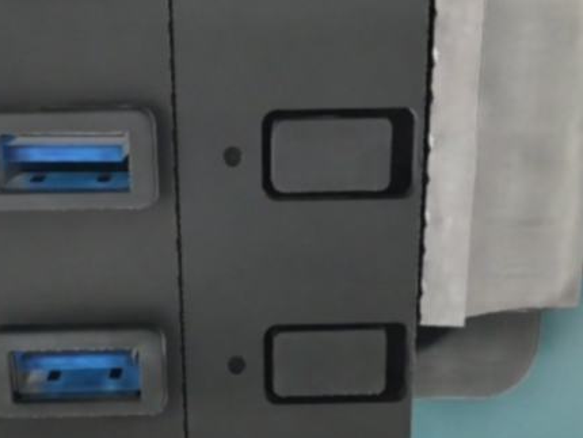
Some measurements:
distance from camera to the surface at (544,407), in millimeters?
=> approximately 151 millimeters
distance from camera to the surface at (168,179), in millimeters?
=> approximately 80 millimeters
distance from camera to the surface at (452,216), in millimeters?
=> approximately 84 millimeters
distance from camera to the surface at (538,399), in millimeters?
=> approximately 151 millimeters
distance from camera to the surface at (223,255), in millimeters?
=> approximately 82 millimeters
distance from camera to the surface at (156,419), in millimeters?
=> approximately 86 millimeters
